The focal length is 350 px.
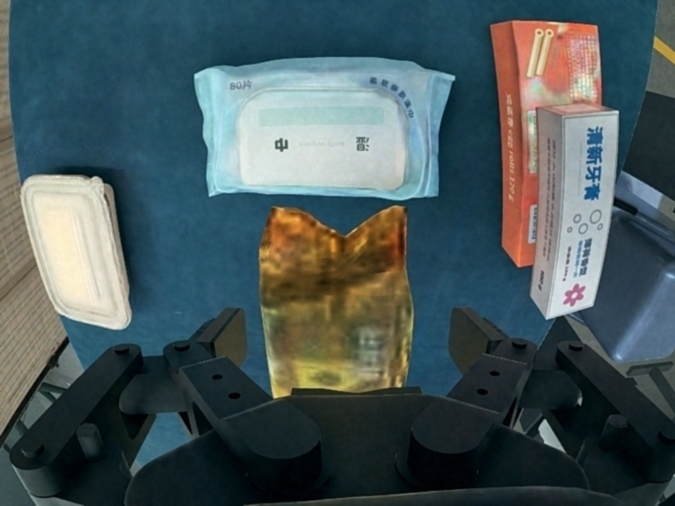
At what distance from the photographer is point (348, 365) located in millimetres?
129

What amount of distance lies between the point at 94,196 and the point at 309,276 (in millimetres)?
269

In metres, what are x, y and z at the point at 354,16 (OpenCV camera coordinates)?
(0.014, -0.192, 0.238)

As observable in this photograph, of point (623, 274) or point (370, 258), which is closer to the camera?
point (370, 258)

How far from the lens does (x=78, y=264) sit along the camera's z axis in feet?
1.012

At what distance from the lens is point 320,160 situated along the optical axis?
22.8 centimetres

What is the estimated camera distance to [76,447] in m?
0.049

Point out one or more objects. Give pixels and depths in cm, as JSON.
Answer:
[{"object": "light blue wipes pack", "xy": [369, 121], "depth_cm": 21.5}, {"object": "orange-red box", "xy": [551, 63], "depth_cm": 21.3}, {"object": "white toothpaste box", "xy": [562, 278], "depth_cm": 26.8}, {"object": "yellow biscuit pack", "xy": [341, 314], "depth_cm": 11.7}]

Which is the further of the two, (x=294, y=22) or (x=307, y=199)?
(x=307, y=199)

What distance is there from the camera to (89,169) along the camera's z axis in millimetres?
299

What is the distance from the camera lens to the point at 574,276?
26.7 cm

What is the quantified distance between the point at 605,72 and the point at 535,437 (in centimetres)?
62.6

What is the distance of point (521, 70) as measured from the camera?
0.717 feet

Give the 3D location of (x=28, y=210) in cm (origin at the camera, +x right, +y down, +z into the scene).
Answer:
(-33.3, -4.6, 27.1)

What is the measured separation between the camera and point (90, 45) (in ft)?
0.768

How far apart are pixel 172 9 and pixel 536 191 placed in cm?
35.6

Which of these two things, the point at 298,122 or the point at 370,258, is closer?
the point at 370,258

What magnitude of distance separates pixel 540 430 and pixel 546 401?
61.2 centimetres
